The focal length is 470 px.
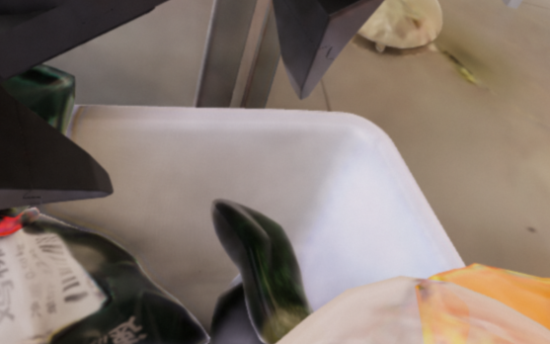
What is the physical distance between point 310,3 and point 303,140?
0.206m

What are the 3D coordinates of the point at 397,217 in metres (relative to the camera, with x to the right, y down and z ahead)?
(0.083, 0.031, 0.316)

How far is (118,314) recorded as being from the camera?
0.969 feet

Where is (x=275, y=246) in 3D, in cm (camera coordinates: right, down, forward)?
(0.0, 3.2, 20.1)

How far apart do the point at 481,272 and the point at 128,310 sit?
0.710 feet

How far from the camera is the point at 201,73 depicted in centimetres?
38.7

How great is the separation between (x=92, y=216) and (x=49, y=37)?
242mm

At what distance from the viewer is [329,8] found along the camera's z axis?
0.124m

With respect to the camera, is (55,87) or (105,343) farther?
(105,343)

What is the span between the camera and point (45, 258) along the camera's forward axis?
277mm

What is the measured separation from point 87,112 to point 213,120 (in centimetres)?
7.6

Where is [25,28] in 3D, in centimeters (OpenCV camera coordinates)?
(-4.9, -2.8, 9.3)

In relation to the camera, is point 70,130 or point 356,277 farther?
point 356,277

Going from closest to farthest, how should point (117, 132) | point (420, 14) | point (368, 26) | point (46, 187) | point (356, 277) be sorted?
point (46, 187) → point (117, 132) → point (356, 277) → point (368, 26) → point (420, 14)

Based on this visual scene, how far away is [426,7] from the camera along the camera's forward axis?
81.3 centimetres

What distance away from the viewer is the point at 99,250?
29.8cm

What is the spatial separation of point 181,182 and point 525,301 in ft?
0.744

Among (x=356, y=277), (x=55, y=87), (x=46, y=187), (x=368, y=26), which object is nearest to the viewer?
(x=46, y=187)

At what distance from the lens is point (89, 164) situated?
0.183 m

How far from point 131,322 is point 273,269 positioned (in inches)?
6.03

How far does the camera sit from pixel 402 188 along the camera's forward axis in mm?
317

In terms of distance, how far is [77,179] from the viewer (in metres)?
0.169

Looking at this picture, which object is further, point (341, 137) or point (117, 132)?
point (341, 137)
